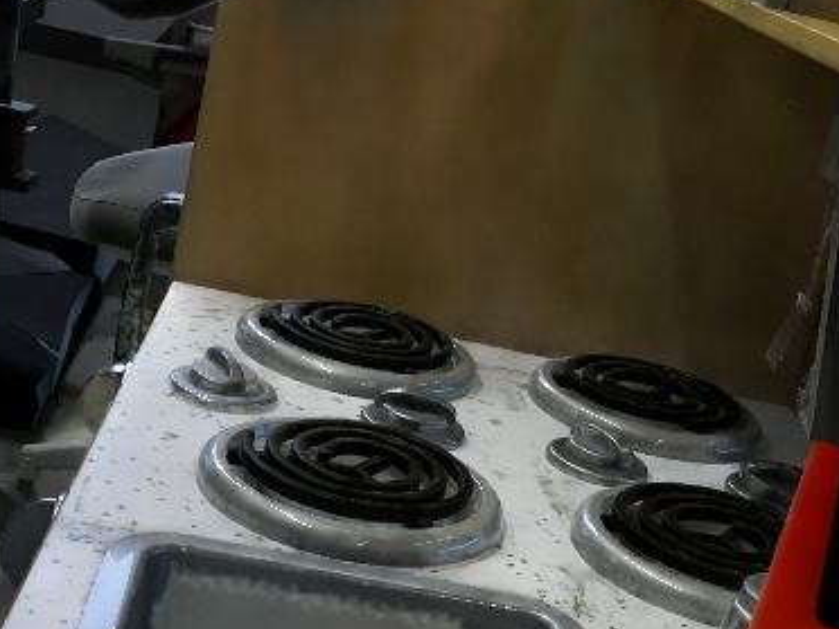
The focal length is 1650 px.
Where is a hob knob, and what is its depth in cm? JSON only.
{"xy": [587, 449], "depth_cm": 81.7}
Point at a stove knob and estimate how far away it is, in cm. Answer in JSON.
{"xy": [231, 382], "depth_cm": 78.5}
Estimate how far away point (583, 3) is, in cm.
93.8
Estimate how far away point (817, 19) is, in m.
0.64
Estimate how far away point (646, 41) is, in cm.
94.7
